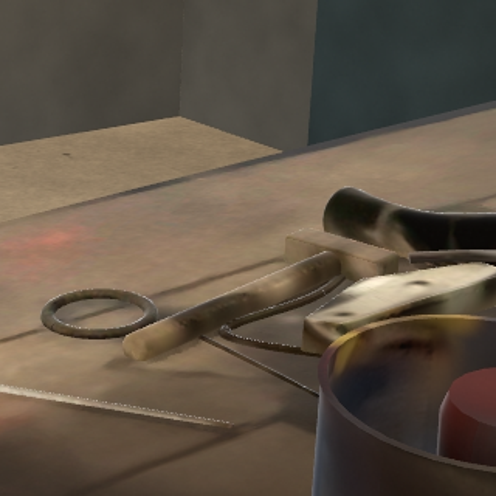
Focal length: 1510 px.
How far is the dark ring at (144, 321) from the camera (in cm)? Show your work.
True span ≈ 6.1 cm
Opposite edges: (40, 313), (157, 313)
Span in pixels = 157 - 40 = 117 px
Distance = focal length × true span / span in pixels = 1510 × 6.1 / 117 = 78.7 cm
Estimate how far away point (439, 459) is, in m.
0.384
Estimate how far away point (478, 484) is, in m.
0.382
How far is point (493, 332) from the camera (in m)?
0.472
